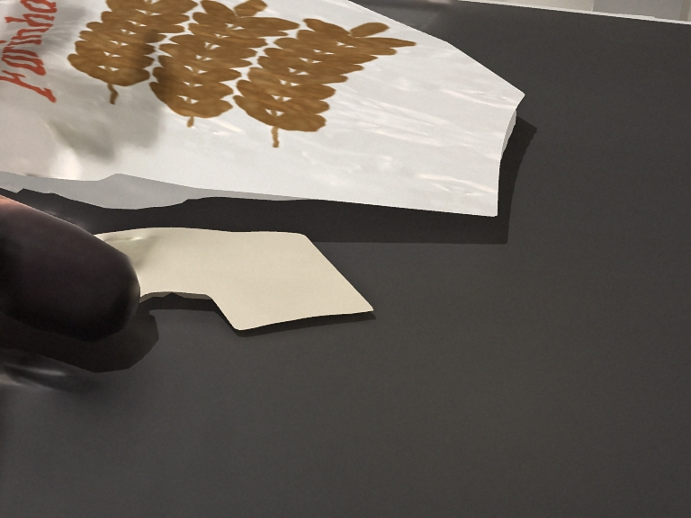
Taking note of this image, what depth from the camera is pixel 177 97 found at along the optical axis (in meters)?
0.994

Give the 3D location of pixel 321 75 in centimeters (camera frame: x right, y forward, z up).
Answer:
(-1.7, 104.3, 13.0)

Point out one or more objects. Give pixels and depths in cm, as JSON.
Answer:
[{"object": "white plastic bag", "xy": [115, 97], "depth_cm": 98.2}]

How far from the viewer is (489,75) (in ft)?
3.613

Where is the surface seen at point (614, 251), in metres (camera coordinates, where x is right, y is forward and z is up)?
(0.185, 1.018, 0.005)

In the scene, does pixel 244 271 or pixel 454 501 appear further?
pixel 244 271

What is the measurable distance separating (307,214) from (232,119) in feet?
0.283

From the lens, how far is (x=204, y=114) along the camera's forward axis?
992mm

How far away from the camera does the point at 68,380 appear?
896 millimetres

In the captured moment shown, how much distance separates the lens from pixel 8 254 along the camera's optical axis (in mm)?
884

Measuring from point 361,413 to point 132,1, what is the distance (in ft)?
1.171

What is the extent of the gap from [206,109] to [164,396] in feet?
0.696

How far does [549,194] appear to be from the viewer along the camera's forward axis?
1061 millimetres

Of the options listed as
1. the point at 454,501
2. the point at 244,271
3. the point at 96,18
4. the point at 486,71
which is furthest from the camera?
the point at 486,71

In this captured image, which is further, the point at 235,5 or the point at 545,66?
the point at 545,66

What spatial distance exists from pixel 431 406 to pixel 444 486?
0.205 feet

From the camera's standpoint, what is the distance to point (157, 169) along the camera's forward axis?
0.965 m

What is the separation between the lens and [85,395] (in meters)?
0.888
